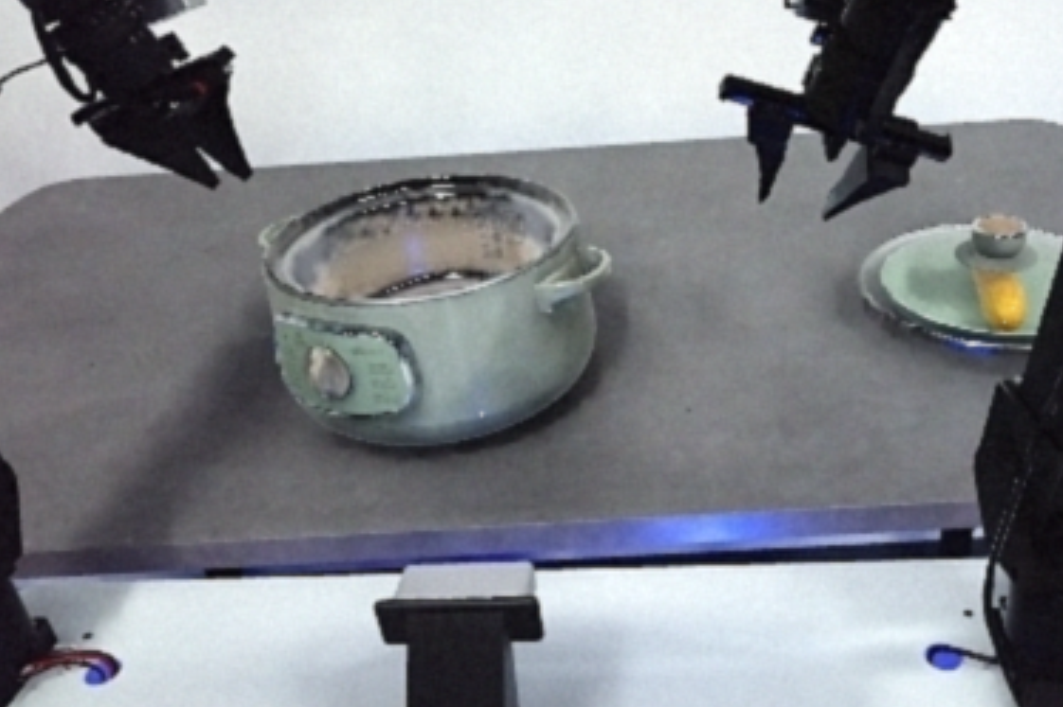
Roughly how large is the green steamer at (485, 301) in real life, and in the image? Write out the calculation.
Real size ~ 23.4 cm
Edges: (273, 336), (602, 283)
Size in the image = sqrt((602 - 273)**2 + (336 - 283)**2) = 333 px
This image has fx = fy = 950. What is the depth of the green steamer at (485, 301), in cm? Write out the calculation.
Distance from the camera = focal length * real size / size in the image = 950 * 23.4 / 333 = 66.8 cm
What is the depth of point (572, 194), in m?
1.147
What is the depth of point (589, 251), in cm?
72.2
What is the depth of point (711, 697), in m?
0.498
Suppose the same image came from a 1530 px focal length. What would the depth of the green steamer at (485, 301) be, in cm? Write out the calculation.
Distance from the camera = focal length * real size / size in the image = 1530 * 23.4 / 333 = 107.5 cm
